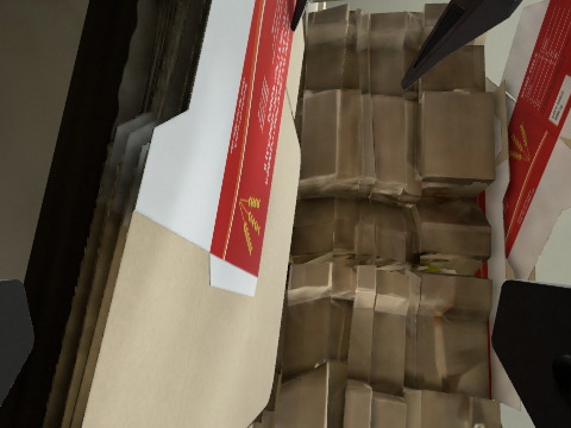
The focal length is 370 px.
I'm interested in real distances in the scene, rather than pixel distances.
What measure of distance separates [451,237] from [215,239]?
32.7cm

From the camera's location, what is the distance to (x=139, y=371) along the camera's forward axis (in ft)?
0.342

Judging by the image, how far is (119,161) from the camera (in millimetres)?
110

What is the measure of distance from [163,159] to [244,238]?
0.318 feet

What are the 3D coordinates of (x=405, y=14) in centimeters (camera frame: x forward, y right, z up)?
(46.2, 14.5, 24.3)

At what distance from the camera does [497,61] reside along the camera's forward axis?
1.649 meters

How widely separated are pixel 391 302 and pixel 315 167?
0.163 meters

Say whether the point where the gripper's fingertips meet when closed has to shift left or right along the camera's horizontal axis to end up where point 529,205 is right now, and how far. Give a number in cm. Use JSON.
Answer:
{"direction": "right", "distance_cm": 22.1}

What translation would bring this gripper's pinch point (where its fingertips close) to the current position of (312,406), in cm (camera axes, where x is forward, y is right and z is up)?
(27.7, 2.9, -16.1)

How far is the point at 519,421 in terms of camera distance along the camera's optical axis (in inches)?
52.16

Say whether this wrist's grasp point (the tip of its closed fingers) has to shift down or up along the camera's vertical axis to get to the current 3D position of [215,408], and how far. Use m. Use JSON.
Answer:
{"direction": "down", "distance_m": 0.074}

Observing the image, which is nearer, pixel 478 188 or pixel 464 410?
pixel 464 410

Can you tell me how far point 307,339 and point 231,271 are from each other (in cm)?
22.8

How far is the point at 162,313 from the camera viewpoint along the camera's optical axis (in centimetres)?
11.5

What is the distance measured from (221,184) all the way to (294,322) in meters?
0.260

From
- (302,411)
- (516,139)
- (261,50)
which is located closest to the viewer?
(261,50)

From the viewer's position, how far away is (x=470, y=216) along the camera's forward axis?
0.422 m

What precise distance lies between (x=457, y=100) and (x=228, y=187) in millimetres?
359

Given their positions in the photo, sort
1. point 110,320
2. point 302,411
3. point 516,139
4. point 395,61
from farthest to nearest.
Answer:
point 395,61, point 516,139, point 302,411, point 110,320

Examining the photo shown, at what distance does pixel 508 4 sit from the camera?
0.219 m

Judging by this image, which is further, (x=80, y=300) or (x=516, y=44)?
(x=516, y=44)

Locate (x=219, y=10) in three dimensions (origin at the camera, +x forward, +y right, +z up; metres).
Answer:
(0.138, -0.025, 0.076)

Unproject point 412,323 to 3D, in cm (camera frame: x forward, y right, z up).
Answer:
(40.8, 13.5, -11.8)

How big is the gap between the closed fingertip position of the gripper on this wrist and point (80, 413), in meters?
0.060

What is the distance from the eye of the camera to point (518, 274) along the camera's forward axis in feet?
1.166

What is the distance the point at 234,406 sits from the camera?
0.687 feet

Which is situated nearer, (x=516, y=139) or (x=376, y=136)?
(x=516, y=139)
